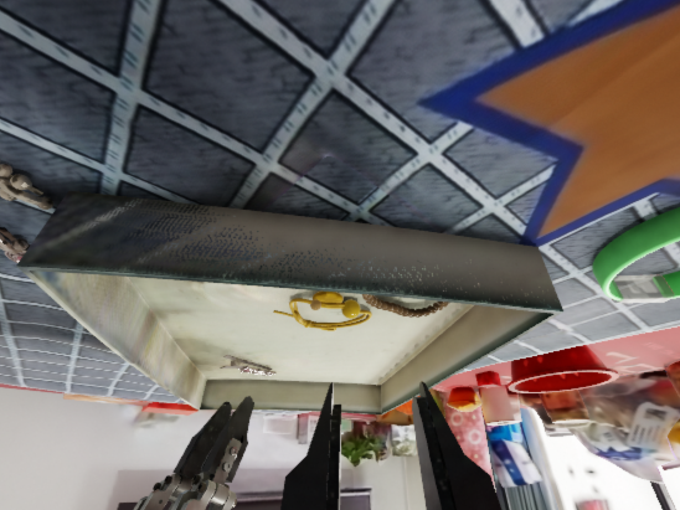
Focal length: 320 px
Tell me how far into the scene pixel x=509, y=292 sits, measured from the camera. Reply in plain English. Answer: Roughly 13.4 centimeters from the viewpoint.
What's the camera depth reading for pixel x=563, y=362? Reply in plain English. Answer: I'd estimate 51.7 centimeters.
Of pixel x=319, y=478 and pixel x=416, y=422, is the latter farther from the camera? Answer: yes
